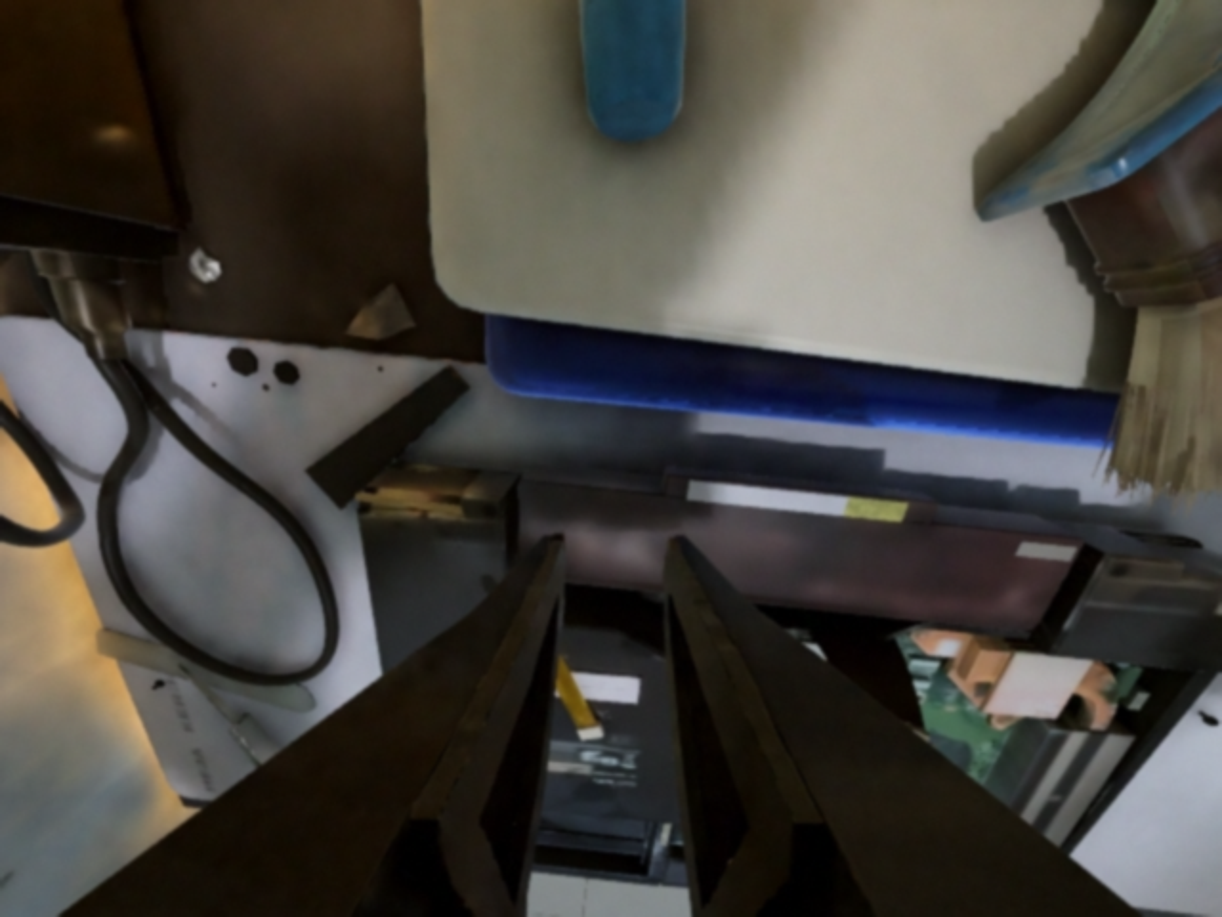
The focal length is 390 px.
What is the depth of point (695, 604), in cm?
6.3
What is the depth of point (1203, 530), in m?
0.162
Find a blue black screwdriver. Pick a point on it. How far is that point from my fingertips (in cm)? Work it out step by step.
Where the fingertips would meet: pixel (614, 557), depth ≈ 9.8 cm
Blue black screwdriver: pixel (648, 48), depth ≈ 6.3 cm
Forward = object depth − fingertip depth = 6.3 − 9.8 = -3.5 cm
Right of the fingertips ≈ 0.5 cm
Down from the fingertips ≈ -9.0 cm
Distance = √(forward² + right² + down²) = √((-3.5)² + 0.5² + (-9.0)²) = 9.7 cm
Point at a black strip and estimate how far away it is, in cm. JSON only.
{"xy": [380, 444], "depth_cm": 16.3}
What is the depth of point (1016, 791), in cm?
17.7
